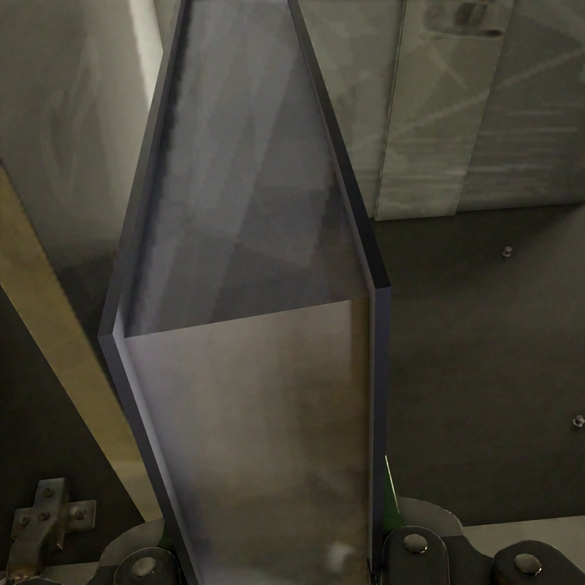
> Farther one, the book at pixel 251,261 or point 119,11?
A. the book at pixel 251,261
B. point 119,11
B
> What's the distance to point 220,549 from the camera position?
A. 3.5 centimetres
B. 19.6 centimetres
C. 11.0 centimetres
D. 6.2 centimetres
C
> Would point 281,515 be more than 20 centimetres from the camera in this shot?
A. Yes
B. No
B
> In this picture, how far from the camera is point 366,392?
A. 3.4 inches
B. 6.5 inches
A
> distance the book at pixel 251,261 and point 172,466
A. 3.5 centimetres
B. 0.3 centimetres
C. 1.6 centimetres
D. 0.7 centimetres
A
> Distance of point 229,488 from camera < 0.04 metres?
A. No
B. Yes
A
